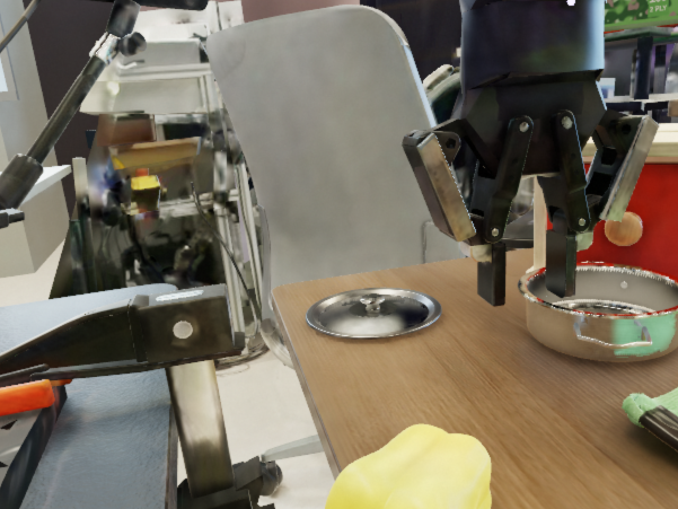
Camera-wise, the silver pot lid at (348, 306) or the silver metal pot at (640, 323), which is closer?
The silver metal pot sits closer.
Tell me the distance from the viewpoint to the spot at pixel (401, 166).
Around 82.3 centimetres.
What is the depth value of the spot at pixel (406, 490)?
That's 16.0 centimetres.
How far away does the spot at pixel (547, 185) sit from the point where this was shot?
The camera is 32.0 centimetres from the spot at pixel (547, 185).
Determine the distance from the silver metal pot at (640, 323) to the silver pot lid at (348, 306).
Estimated: 19.6 centimetres.
